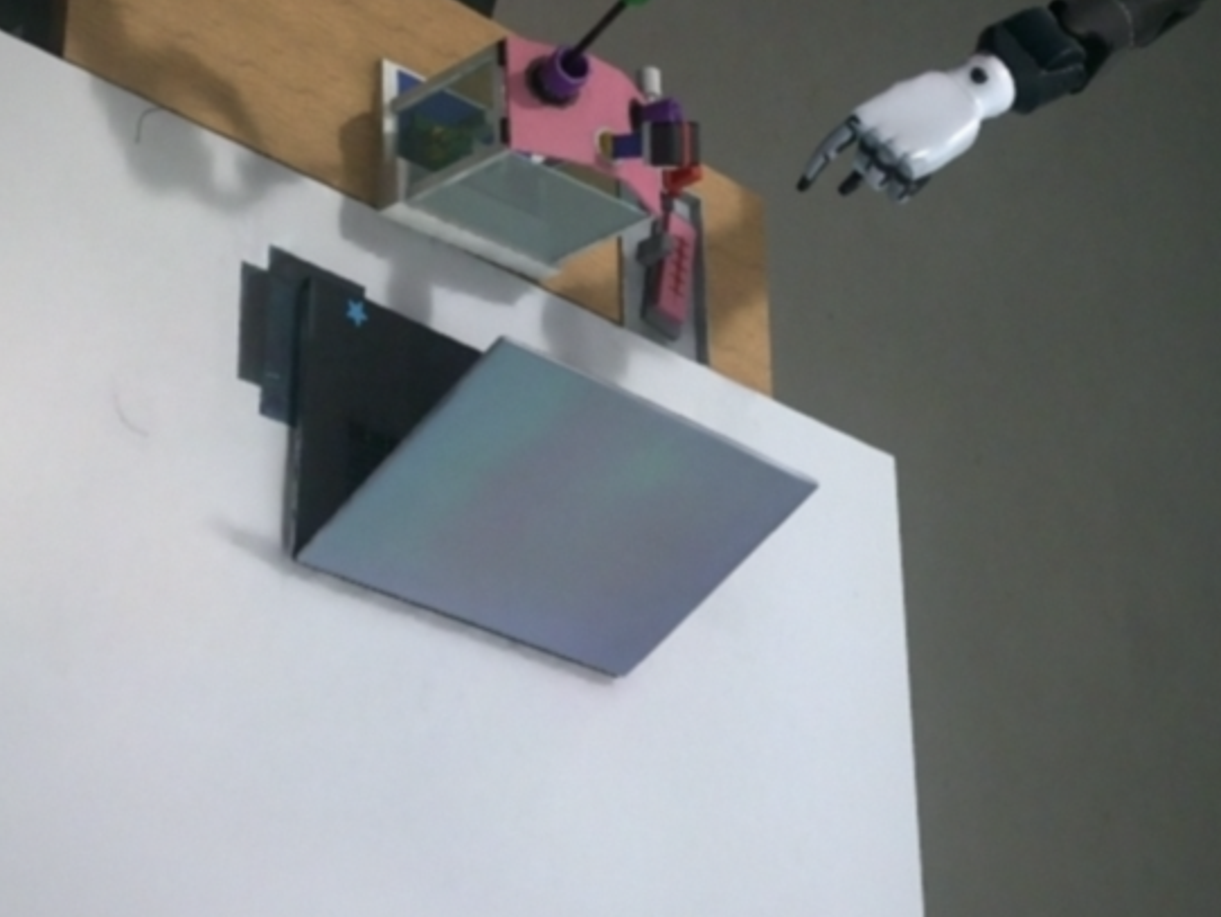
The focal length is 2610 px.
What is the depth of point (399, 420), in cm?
213.1
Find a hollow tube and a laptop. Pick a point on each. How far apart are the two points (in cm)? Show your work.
Hollow tube: pixel (577, 70), depth ≈ 213.5 cm
Laptop: pixel (526, 435), depth ≈ 198.9 cm
Difference across the image ≈ 30.4 cm
Depth difference = 213.5 − 198.9 = 14.6 cm
Total distance = √(difference across the image² + depth difference²) = √(30.4² + 14.6²) = 33.7 cm
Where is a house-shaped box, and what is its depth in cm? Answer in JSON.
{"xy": [505, 203], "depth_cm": 220.6}
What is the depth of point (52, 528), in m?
1.856
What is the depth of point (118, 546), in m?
1.895
